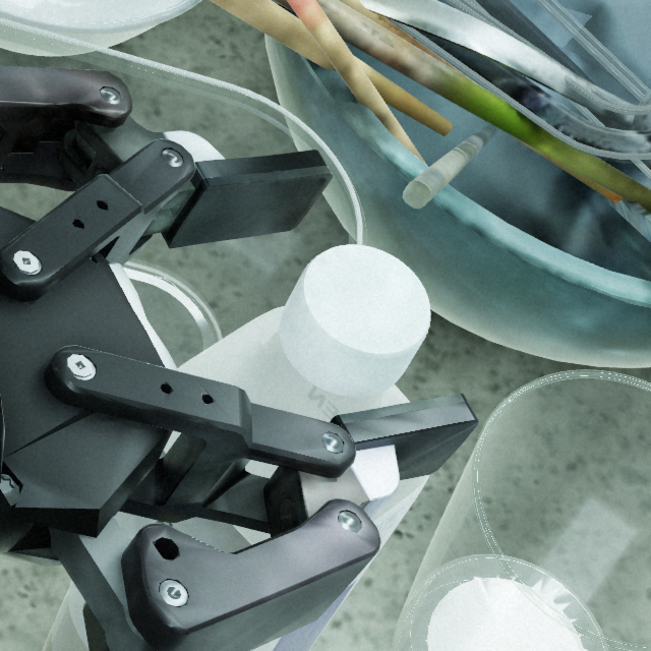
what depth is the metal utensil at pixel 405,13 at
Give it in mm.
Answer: 747
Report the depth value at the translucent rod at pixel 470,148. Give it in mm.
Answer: 756
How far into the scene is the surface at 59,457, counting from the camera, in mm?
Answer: 470
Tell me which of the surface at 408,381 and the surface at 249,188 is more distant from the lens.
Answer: surface at 408,381
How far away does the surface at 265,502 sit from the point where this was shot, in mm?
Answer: 512
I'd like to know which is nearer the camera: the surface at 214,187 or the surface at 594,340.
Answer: surface at 214,187
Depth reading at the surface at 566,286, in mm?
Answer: 720
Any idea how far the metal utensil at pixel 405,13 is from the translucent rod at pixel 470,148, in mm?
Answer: 46
